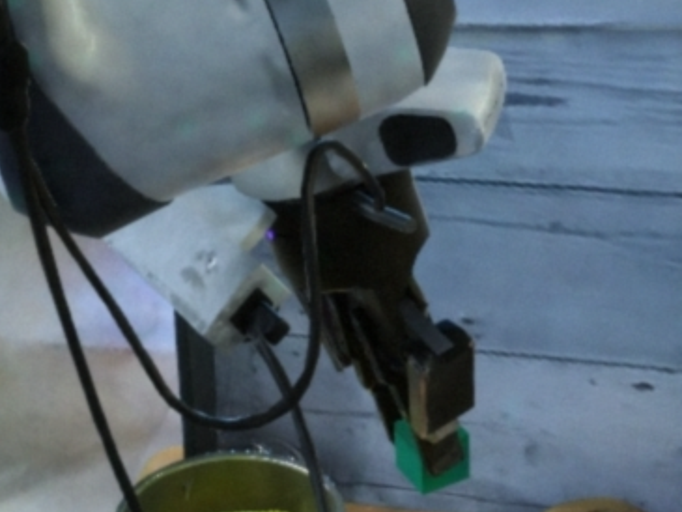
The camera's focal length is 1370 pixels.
Q: Is pixel [17, 391] nearer to the point the photo was taken from than pixel [236, 404]? Answer in JSON.
A: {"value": false}
Q: Need depth of pixel [135, 415] from the camera. [cm] Answer in JSON.
A: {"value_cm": 212.0}
Q: Which one's further back, pixel [10, 363] or pixel [645, 129]? Answer in JSON.
A: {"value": "pixel [10, 363]"}
Q: Depth to pixel [326, 25], please. [cm] Answer in JSON.
A: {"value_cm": 46.8}
Q: What's the range from the camera to pixel [154, 30] in cm? Answer in JSON.
A: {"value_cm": 46.0}
